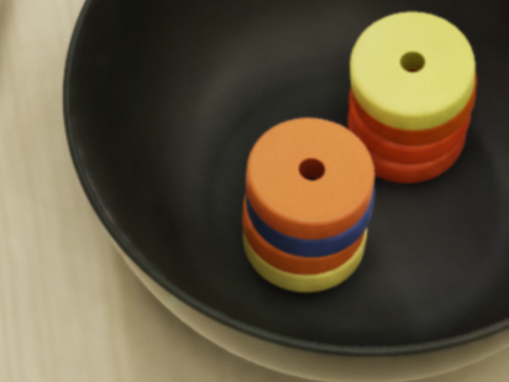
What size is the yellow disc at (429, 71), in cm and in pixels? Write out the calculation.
Real size ~ 3.6 cm
Edge pixels: (350, 71), (474, 71)
Size in the image = 474 - 350 = 124 px
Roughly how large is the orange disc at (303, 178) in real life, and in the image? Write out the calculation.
Real size ~ 3.7 cm
Edge pixels: (246, 178), (374, 178)
Size in the image = 374 - 246 = 128 px
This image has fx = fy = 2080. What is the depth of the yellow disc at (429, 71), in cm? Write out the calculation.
Distance = focal length * real size / size in the image = 2080 * 3.6 / 124 = 60.4 cm
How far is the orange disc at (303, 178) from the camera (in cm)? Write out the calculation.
Distance = focal length * real size / size in the image = 2080 * 3.7 / 128 = 60.1 cm
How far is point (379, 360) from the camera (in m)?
0.548
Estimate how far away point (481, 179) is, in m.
0.643
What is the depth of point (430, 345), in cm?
54.4
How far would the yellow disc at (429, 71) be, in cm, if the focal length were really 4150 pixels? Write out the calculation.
Distance = focal length * real size / size in the image = 4150 * 3.6 / 124 = 120.5 cm
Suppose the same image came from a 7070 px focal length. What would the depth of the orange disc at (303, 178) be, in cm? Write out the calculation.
Distance = focal length * real size / size in the image = 7070 * 3.7 / 128 = 204.4 cm
